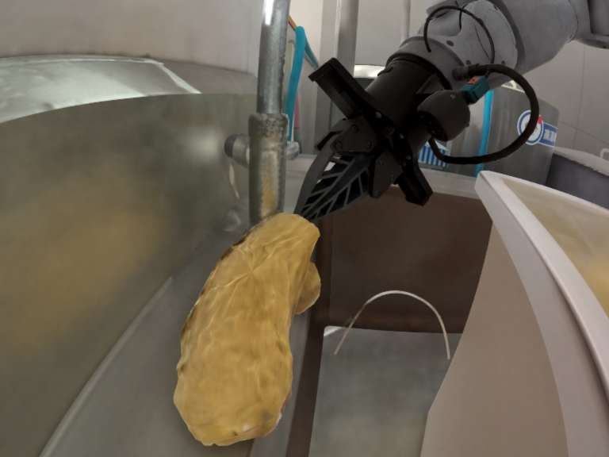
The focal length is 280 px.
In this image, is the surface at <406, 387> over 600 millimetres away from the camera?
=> No
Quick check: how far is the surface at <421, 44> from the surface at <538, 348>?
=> 228 millimetres
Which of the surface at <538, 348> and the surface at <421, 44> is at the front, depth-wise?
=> The surface at <538, 348>
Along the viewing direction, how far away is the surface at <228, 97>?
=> 210 millimetres
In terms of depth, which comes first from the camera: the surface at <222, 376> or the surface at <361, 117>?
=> The surface at <222, 376>
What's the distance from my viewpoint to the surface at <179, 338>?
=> 119 millimetres
